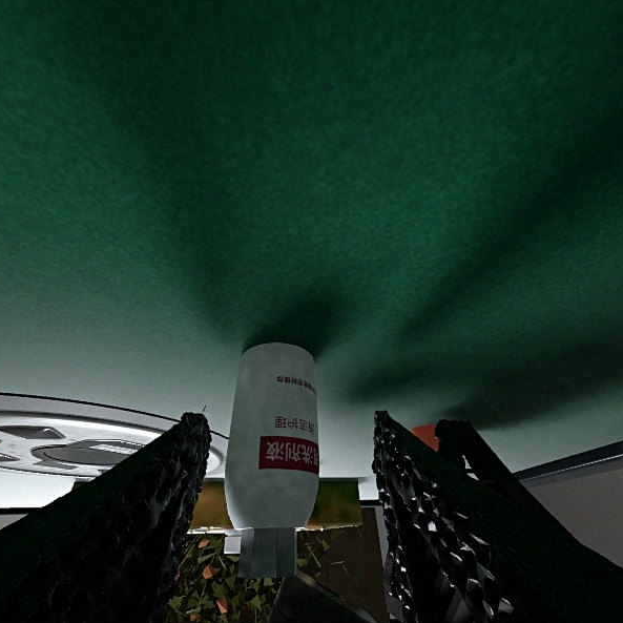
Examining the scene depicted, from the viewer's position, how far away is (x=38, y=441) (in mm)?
173

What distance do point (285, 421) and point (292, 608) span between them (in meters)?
0.08

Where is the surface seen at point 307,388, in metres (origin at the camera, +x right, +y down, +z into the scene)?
(-0.002, 0.025, 0.089)

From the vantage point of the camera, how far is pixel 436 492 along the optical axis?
0.05 meters

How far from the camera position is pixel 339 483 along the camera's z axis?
0.33 metres

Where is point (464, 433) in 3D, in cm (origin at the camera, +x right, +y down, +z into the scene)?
(7.9, 6.6, 15.0)

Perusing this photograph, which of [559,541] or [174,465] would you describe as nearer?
[559,541]

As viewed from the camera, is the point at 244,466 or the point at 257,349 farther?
the point at 257,349

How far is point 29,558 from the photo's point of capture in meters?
0.04

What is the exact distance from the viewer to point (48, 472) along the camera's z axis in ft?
0.79

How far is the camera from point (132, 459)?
2.33 inches

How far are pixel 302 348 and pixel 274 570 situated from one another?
57 mm

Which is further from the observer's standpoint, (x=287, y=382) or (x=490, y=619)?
(x=287, y=382)

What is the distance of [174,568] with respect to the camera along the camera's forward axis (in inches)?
2.66

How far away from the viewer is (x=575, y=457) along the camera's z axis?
253 millimetres

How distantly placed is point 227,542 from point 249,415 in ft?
1.17
